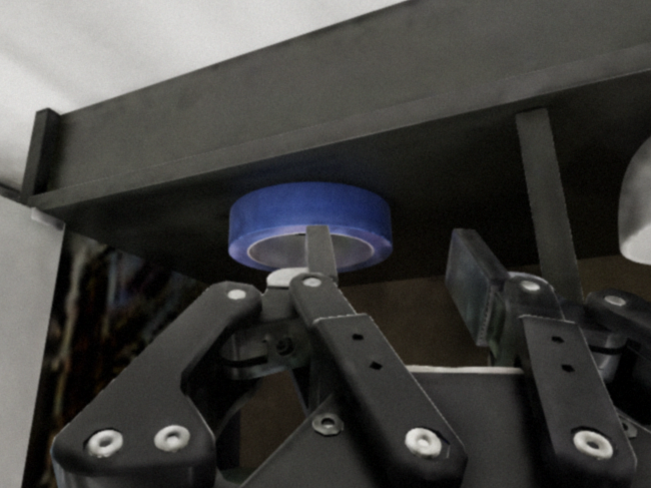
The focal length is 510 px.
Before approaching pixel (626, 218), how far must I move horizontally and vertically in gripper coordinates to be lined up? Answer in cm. Go 11.9 centimetres right and 1.2 centimetres down.
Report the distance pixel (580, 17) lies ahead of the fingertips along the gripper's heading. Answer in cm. That'd be 8.5 centimetres.
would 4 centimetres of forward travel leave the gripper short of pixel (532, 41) Yes
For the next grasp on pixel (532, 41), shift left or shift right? Confirmed: right.
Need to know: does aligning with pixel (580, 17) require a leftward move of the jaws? No
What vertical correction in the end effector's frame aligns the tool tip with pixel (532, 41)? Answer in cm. Shift 6.2 centimetres up.
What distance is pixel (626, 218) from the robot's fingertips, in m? 0.133 metres.
